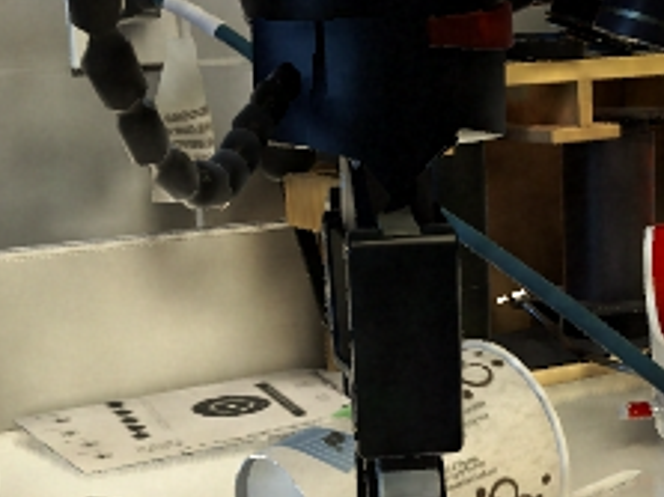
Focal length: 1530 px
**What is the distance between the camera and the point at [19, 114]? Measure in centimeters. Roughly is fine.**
about 90 centimetres

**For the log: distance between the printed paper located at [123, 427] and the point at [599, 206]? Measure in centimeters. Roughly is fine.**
about 34 centimetres

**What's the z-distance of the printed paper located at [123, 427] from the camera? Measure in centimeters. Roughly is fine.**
about 86 centimetres

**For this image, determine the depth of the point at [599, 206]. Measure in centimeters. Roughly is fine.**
about 98 centimetres

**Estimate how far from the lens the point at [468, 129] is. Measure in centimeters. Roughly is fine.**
about 41 centimetres

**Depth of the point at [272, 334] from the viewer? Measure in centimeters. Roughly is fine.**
about 96 centimetres

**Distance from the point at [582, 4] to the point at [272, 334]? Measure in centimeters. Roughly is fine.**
about 53 centimetres

